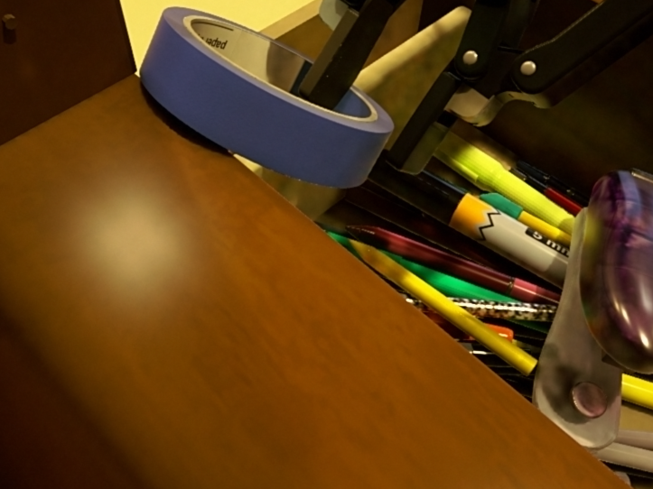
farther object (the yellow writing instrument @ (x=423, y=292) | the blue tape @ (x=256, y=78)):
yellow writing instrument
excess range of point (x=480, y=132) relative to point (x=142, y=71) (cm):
16
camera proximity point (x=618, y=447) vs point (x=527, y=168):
point (x=618, y=447)
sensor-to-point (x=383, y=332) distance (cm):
19
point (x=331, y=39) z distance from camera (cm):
24
